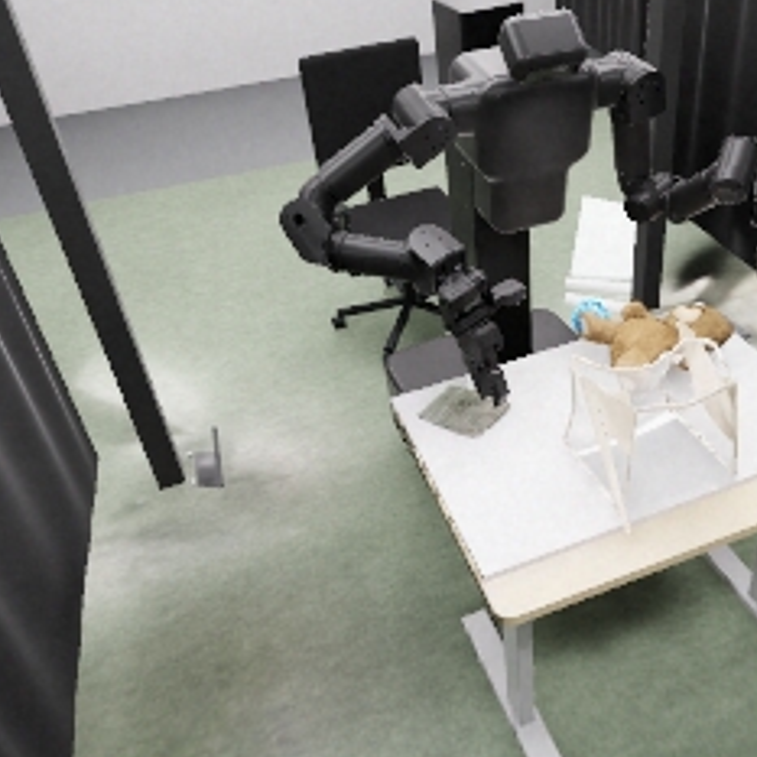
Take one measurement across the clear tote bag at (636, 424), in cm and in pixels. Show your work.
Real size ~ 32.6 cm
Edge pixels: (578, 460), (730, 368)
Size in the image = sqrt((730 - 578)**2 + (460 - 368)**2) = 178 px
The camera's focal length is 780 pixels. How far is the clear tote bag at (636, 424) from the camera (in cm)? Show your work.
Depth = focal length * real size / size in the image = 780 * 32.6 / 178 = 142.9 cm
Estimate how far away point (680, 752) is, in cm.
163.6
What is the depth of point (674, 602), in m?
1.93
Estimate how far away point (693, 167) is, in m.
2.98
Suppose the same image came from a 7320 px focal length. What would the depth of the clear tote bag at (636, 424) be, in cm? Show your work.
Depth = focal length * real size / size in the image = 7320 * 32.6 / 178 = 1340.6 cm
